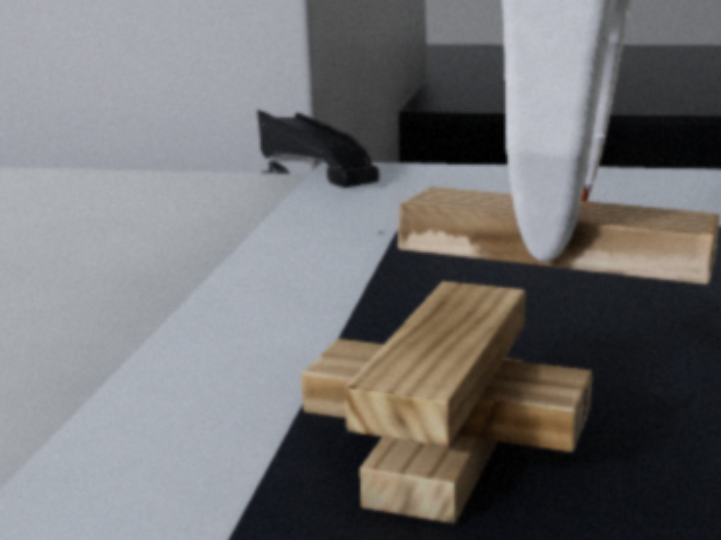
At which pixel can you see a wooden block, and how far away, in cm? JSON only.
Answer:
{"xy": [467, 214], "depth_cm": 20.7}

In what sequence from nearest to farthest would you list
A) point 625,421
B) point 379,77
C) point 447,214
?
point 447,214
point 625,421
point 379,77

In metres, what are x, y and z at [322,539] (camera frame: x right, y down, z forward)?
(-0.008, 0.055, 0.208)

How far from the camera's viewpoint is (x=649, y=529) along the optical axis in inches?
8.07

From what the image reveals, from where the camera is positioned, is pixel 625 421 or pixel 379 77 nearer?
pixel 625 421

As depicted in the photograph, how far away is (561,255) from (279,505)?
0.268 feet

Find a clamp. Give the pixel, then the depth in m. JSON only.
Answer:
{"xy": [361, 169], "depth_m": 0.475}

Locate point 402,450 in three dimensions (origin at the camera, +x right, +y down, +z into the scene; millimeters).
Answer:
(9, 40, 220)

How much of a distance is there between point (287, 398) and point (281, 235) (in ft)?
0.48

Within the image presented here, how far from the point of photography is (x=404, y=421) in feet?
0.66

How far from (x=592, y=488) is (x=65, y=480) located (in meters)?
0.12

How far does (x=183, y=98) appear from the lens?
54.4 centimetres

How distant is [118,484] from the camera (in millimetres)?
235

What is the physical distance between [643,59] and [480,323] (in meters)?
0.88

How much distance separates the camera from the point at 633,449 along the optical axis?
0.774 feet

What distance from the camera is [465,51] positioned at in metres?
1.12

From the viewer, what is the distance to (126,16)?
535 mm

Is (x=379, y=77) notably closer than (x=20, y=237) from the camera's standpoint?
No

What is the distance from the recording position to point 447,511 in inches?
8.23
